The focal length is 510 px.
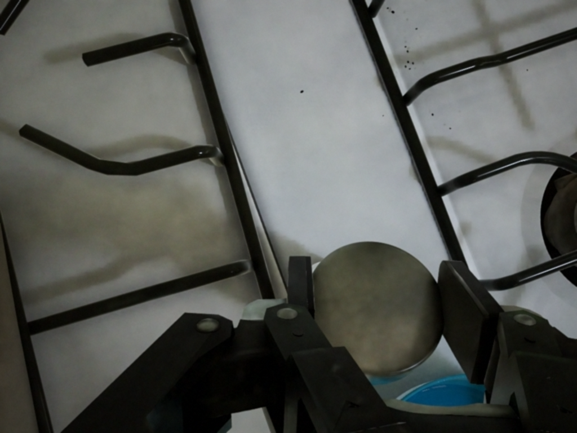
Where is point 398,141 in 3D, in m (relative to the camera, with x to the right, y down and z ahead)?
(0.064, -0.044, 0.297)

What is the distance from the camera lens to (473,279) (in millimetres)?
150

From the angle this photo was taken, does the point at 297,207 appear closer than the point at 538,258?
Yes

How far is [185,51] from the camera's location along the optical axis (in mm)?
256

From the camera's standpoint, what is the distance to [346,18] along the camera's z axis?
0.994ft

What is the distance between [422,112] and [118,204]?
19.4 cm

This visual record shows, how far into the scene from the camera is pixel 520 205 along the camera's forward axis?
322 mm

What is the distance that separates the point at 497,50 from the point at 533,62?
0.082 ft

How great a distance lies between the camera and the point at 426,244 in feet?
0.956

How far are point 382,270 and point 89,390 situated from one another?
17.7cm

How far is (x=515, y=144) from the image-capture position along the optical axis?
32.6 centimetres

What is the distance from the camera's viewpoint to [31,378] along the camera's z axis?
0.225 meters

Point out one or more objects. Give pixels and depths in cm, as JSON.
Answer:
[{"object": "stove grate", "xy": [189, 47], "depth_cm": 25.6}]

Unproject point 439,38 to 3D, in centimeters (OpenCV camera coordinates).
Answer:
(9.8, -11.6, 33.1)

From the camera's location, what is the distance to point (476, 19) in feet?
1.094

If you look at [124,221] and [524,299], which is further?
[524,299]

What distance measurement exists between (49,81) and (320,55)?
0.152m

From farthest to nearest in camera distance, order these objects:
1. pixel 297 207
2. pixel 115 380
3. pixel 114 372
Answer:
pixel 297 207
pixel 114 372
pixel 115 380
